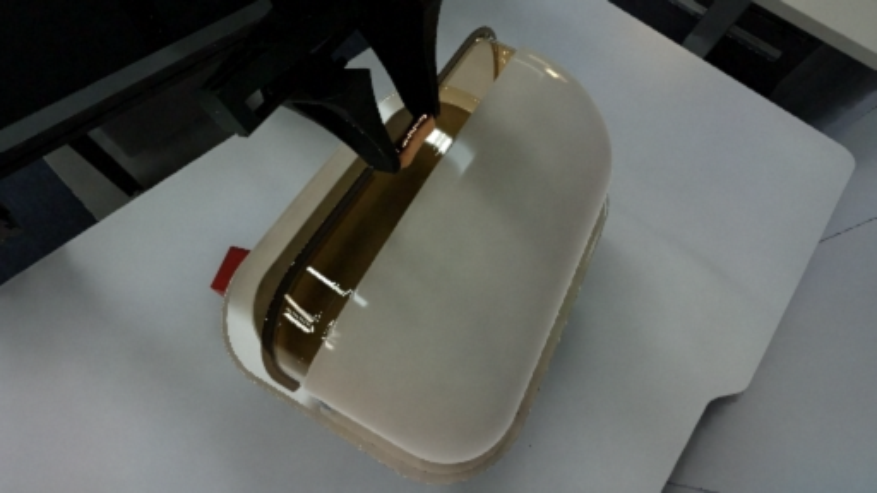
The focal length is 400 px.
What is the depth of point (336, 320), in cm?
20.2
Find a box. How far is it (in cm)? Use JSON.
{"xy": [415, 262], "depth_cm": 21.4}
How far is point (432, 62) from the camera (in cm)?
23.1
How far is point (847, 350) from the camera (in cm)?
39.1
